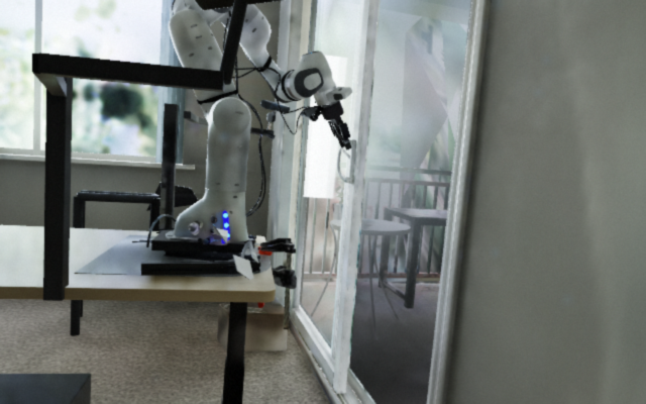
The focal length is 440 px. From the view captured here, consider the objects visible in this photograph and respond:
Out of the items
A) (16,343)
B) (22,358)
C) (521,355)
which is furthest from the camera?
(16,343)

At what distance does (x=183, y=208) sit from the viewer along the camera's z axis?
120.90 inches

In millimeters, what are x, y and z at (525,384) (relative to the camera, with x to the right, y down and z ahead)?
(363, 326, 793)

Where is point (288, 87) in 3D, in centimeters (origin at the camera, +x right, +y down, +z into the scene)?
(-11.4, -37.5, 144.9)

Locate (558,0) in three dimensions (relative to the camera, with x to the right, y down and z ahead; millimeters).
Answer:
(405, -346, 760)

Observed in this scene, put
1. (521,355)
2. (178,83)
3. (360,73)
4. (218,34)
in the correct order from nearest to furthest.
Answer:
(178,83), (521,355), (360,73), (218,34)

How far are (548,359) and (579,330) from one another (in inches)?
3.44

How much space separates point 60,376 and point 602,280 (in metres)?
1.60

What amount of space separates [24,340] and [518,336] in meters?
2.32

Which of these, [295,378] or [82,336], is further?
[82,336]

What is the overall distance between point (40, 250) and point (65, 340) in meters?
1.32

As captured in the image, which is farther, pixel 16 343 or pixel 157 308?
pixel 157 308

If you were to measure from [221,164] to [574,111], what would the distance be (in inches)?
32.33

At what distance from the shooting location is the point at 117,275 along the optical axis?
98.4 cm

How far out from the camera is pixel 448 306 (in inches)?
39.59

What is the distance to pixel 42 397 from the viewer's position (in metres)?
1.35

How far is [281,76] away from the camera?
1.49 metres

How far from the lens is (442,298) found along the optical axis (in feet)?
3.42

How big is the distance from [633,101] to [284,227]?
6.625 ft

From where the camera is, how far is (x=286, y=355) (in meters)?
2.24

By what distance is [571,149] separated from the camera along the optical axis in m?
0.72

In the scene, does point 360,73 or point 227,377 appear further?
point 360,73

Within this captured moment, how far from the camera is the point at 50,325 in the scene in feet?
7.80
